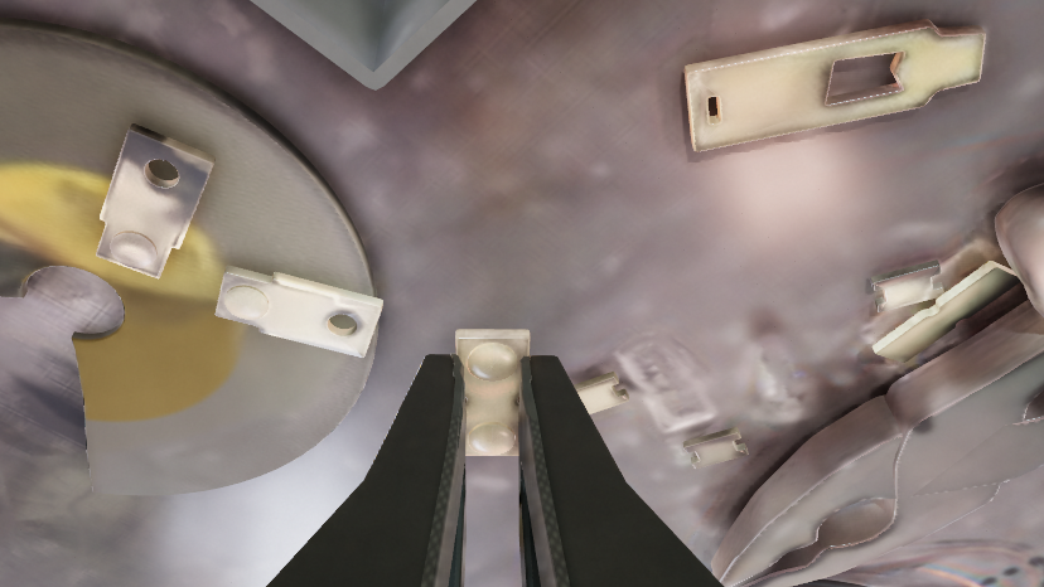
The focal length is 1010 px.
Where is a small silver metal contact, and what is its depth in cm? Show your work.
Pixel: (291, 296)
Edge pixels: (220, 290), (374, 328)
Size in pixels = √((374 - 220)² + (328 - 290)²) = 159 px
True size ≈ 2.5 cm
Distance = focal length × true size / size in pixels = 1010 × 2.5 / 159 = 15.9 cm
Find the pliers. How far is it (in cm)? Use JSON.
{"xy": [952, 452], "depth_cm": 17.1}
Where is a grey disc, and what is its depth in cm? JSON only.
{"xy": [220, 404], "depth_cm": 18.2}
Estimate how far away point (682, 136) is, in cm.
14.7
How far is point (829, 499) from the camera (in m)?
0.18
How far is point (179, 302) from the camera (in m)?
0.17
